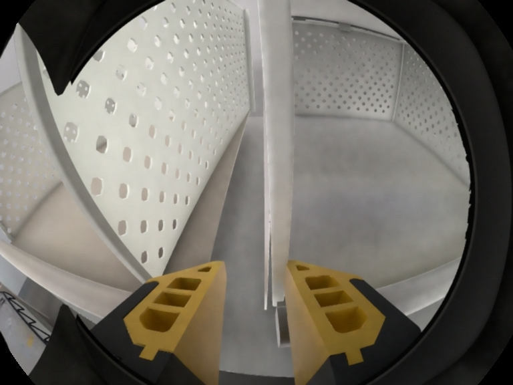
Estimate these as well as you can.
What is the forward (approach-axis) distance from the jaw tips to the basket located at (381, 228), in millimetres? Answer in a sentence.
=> For the fingertips to be even with the basket located at (381, 228), the arm must advance 55 millimetres.
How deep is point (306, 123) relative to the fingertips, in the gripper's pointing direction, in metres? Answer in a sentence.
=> Depth-wise, along the approach, point (306, 123) lies in front of the fingers by 0.319 metres.
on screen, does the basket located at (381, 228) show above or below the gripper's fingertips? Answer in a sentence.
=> In the frame, the basket located at (381, 228) is above the gripper's fingertips.
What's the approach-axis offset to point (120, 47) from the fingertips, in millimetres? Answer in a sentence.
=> Point (120, 47) lies ahead of the gripper tips, along the gripper axis, by 18 millimetres.
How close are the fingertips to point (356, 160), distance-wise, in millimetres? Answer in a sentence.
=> Point (356, 160) is located 224 millimetres from the end effector's fingertips.
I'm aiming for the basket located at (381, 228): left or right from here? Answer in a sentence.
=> Horizontally, the basket located at (381, 228) is offset from the gripper to the right.
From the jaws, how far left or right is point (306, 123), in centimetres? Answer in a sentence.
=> To line the gripper up with point (306, 123), it needs to move 10.2 centimetres right.
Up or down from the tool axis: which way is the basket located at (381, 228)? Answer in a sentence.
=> For pointing at the basket located at (381, 228), the required vertical shift in the gripper's frame is down.
